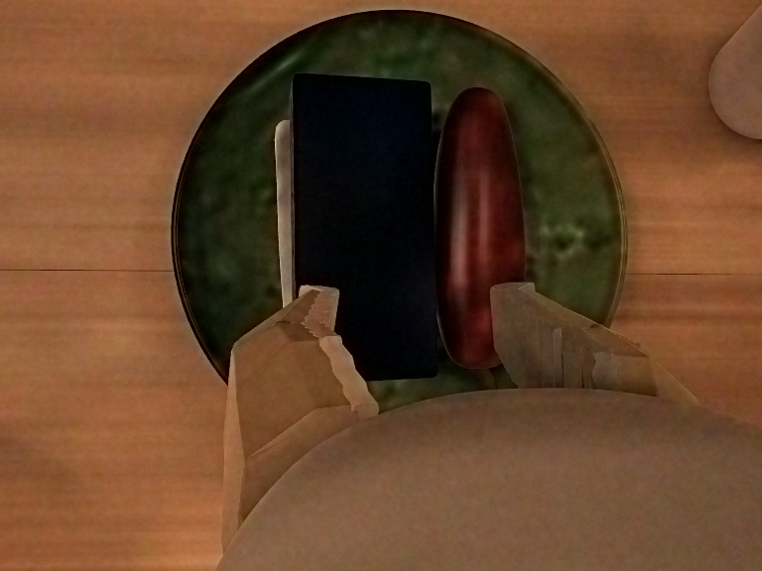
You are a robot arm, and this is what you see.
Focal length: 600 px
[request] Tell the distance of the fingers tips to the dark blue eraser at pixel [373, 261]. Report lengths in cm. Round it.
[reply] 5 cm
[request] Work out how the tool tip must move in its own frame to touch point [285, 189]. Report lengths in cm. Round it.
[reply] left: 6 cm; up: 3 cm; forward: 8 cm
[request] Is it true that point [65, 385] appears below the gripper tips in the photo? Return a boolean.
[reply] true
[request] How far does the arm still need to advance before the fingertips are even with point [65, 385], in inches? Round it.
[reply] 3 in
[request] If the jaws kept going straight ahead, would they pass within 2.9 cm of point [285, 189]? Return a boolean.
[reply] false
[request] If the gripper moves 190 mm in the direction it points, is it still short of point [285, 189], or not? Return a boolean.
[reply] false
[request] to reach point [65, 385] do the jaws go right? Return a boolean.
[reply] false
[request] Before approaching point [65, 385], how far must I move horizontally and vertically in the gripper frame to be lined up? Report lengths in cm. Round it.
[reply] left: 18 cm; down: 7 cm
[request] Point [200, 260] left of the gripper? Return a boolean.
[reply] true
